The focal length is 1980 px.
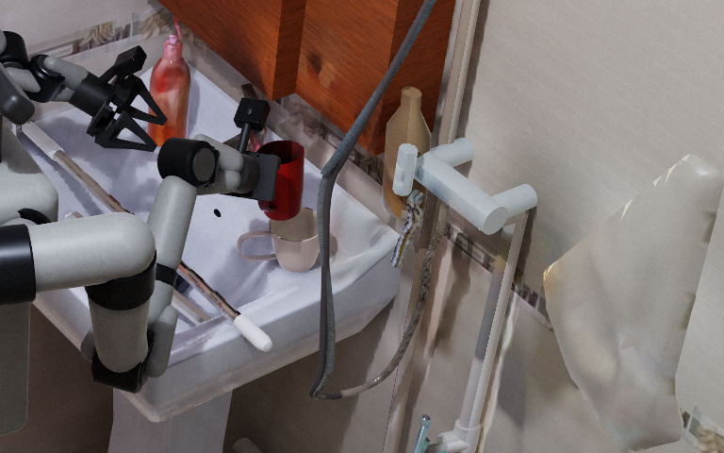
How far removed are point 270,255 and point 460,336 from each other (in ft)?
1.054

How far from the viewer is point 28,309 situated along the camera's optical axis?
2.548m

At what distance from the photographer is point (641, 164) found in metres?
2.611

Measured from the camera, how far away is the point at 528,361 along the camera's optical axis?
2.930m

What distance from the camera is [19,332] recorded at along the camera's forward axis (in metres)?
2.556

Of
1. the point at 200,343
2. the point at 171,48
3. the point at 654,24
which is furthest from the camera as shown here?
the point at 171,48

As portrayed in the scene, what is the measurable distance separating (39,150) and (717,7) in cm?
127.9

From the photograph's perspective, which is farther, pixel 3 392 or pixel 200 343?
pixel 200 343

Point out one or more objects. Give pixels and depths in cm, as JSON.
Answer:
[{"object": "dark grey ribbed hose", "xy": [350, 138], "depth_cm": 279.4}, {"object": "mottled strip", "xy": [407, 233], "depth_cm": 279.6}, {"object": "pole", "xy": [238, 318], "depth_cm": 291.0}]

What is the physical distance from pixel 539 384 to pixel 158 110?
71.6cm

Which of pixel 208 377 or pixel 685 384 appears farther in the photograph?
pixel 208 377

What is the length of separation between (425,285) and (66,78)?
61.7 cm

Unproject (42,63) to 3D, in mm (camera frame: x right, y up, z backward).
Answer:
(-473, 241, -2934)

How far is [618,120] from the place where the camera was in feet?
8.587

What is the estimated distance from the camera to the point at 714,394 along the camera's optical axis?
264.5cm

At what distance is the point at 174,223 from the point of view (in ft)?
8.783

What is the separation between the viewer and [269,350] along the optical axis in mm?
2987

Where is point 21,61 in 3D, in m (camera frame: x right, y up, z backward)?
(-0.502, 0.242, -2.916)
